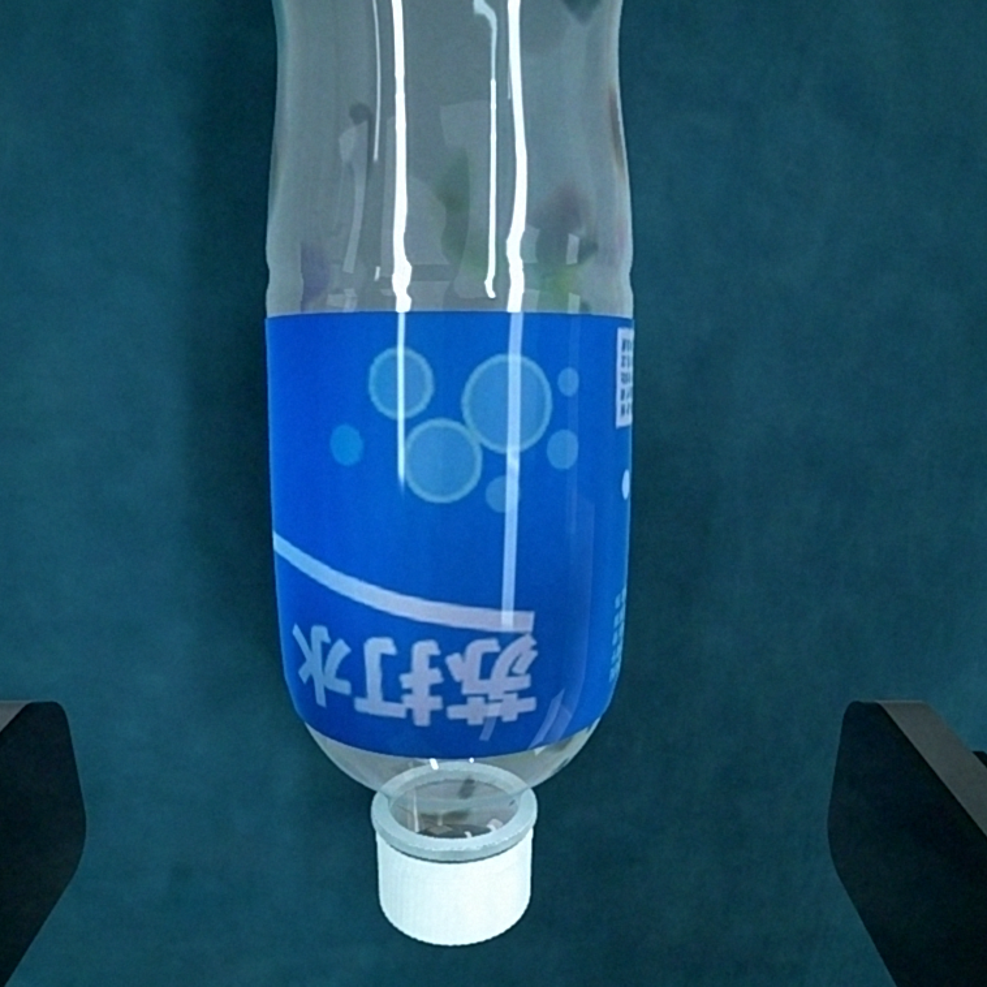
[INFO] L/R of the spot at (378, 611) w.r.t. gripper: Left
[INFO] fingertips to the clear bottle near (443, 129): 0.080 meters
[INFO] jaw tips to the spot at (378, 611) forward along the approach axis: 0.026 meters
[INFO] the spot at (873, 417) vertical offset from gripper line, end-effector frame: 0.005 meters up
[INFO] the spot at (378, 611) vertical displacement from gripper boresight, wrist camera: 0.003 meters up
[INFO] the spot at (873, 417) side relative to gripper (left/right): Right
